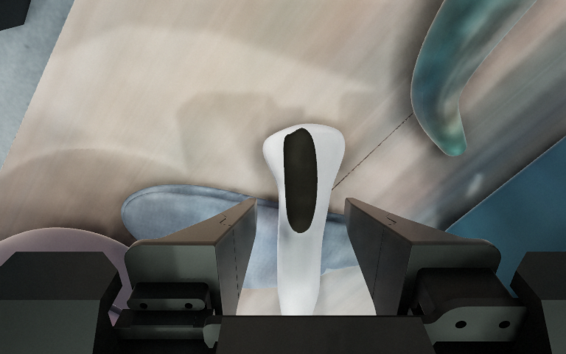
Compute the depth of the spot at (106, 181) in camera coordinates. 0.192 meters
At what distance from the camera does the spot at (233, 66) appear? 0.159 meters
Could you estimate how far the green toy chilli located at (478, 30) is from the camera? 0.126 meters
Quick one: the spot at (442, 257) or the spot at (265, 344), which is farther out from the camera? The spot at (442, 257)
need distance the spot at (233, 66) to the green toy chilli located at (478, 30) 0.099 meters
